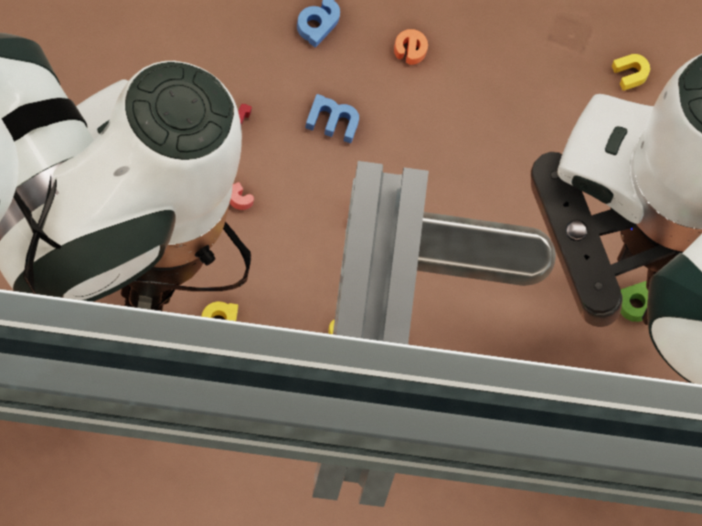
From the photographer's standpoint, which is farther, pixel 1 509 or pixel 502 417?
pixel 1 509

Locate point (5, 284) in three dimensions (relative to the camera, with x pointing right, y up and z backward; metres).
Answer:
(-0.251, -0.016, -2.638)

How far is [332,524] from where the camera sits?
2597 mm

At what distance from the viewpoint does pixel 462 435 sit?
4.467 feet

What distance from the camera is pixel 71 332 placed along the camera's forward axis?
1.363 m

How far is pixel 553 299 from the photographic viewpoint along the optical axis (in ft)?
8.766

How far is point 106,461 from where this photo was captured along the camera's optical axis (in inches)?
102.27

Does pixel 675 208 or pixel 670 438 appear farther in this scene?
pixel 675 208

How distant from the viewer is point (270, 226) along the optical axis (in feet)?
8.767

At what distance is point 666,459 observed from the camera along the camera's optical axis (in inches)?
53.76

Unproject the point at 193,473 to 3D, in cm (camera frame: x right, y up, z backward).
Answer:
(-11.3, -15.1, -260.1)

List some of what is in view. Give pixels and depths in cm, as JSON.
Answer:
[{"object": "orange round letter", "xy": [415, 39], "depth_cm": 272.3}]

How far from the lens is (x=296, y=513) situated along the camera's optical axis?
102.24 inches

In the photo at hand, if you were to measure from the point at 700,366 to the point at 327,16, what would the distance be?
546 millimetres

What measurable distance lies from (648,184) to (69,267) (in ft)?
1.294

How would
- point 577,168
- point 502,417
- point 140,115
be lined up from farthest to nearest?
point 577,168
point 140,115
point 502,417

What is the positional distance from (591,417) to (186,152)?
2.996 feet

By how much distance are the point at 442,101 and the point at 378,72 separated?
0.174 ft
